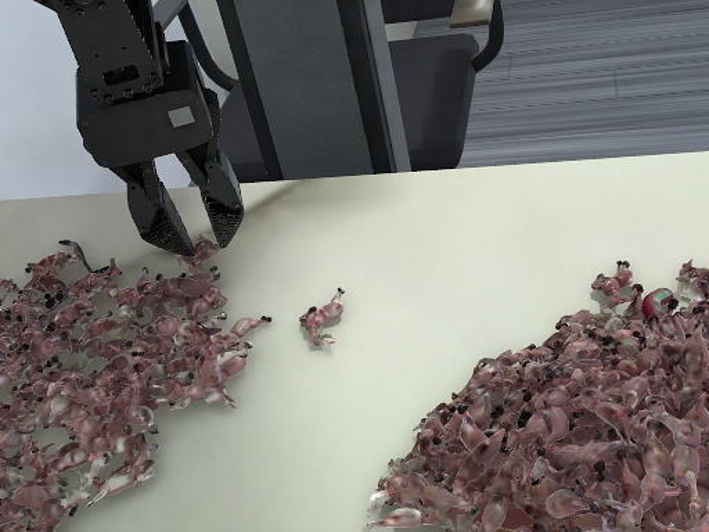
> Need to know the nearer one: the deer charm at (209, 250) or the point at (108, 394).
point at (108, 394)
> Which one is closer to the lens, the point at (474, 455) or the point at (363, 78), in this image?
point at (474, 455)
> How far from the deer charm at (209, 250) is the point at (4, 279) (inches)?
7.2
